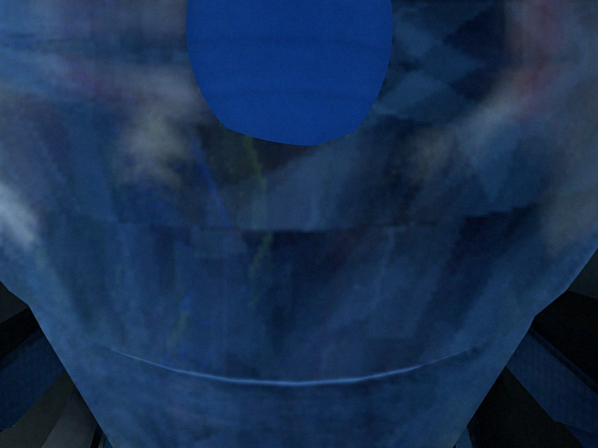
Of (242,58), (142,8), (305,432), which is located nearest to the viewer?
(142,8)

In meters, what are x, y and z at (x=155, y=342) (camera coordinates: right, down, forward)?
(-0.010, 0.008, 0.029)

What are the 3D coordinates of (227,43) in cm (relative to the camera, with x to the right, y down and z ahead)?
(-1.6, -3.9, 9.0)

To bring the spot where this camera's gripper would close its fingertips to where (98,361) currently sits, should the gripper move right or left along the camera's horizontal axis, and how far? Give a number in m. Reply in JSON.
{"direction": "left", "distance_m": 0.017}

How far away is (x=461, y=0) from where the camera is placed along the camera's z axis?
1.6 centimetres

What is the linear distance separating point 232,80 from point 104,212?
7.9 cm

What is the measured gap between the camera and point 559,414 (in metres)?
0.06

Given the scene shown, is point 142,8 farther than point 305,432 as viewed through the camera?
No

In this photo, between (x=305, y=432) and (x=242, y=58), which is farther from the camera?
(x=242, y=58)

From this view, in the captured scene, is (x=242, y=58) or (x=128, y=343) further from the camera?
(x=242, y=58)

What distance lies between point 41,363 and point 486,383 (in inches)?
2.45

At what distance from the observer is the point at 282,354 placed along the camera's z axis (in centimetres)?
2.8

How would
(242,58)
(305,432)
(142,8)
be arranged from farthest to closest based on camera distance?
(242,58) → (305,432) → (142,8)

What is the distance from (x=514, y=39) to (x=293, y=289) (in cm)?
1.6

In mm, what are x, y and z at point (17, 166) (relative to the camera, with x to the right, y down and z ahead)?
(-14, -3, 21)

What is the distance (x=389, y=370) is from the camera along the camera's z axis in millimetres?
31

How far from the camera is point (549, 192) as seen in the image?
0.02 metres

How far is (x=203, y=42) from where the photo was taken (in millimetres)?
88

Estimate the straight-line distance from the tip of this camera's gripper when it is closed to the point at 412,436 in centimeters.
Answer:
5.9

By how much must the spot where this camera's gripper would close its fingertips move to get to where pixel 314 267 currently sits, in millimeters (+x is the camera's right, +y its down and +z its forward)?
(4, -9, -78)

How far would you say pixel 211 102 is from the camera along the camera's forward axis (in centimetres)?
9.6

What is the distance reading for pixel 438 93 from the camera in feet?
0.06

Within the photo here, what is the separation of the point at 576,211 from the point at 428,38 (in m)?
0.02

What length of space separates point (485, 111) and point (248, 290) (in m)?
0.01

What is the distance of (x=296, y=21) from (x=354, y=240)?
8.1 centimetres

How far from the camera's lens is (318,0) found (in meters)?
0.09
